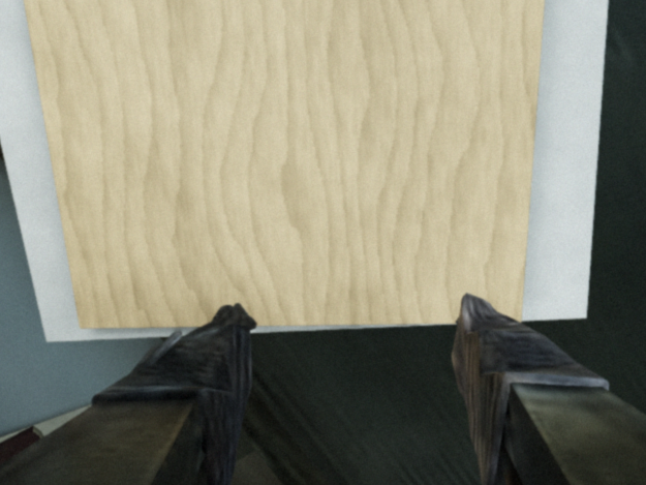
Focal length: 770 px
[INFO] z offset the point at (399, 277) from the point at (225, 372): 52 millimeters
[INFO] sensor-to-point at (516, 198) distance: 145 millimeters
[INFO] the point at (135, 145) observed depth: 144 millimeters
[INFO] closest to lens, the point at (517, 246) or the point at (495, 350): the point at (495, 350)
